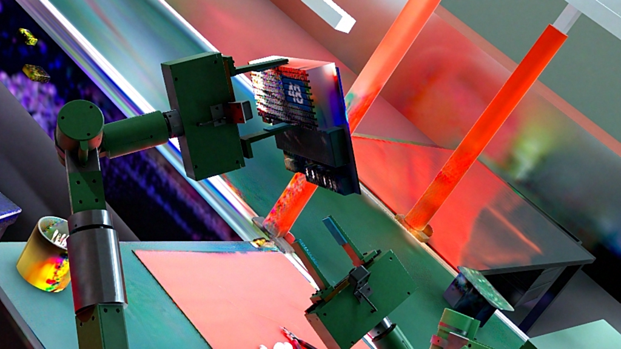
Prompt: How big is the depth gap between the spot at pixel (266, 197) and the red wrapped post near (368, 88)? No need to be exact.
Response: 1 foot.

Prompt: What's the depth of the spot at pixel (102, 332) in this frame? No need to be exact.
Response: 4 feet.

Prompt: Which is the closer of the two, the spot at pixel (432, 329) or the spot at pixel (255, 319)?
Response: The spot at pixel (255, 319).

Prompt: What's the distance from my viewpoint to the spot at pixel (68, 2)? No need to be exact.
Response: 9 feet.

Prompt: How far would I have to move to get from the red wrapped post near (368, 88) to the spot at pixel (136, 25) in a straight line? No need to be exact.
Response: 3 feet.

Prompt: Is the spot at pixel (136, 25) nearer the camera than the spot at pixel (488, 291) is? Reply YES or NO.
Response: NO.

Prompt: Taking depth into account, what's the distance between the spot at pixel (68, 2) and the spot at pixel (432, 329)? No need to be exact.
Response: 4 feet.

